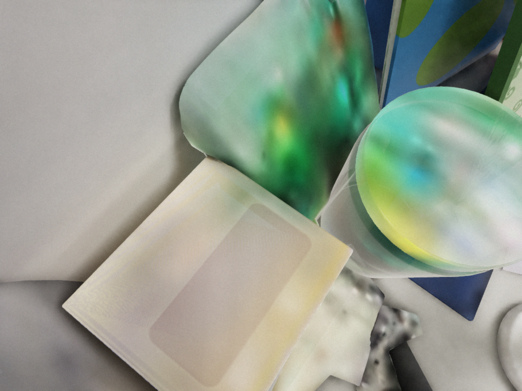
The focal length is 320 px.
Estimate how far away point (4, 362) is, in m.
0.100
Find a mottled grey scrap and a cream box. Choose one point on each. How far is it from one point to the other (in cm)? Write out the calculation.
Mottled grey scrap: pixel (396, 325), depth ≈ 22.7 cm
Cream box: pixel (249, 296), depth ≈ 13.8 cm
Gap across the image ≈ 11.1 cm
Depth gap = 22.7 - 13.8 = 8.9 cm
Straight-line distance = √(gap across the image² + depth gap²) = √(11.1² + 8.9²) = 14.2 cm
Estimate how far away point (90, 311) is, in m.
0.130
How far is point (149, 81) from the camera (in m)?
0.125
